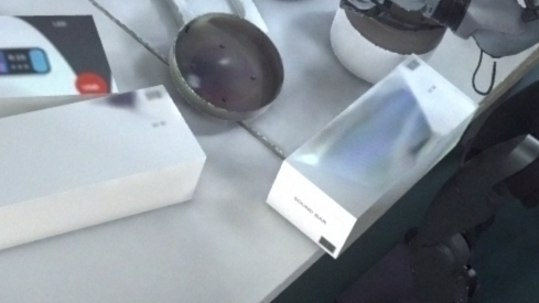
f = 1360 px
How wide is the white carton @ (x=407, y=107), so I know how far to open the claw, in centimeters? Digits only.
16

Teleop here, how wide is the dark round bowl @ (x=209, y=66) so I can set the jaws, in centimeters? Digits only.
18

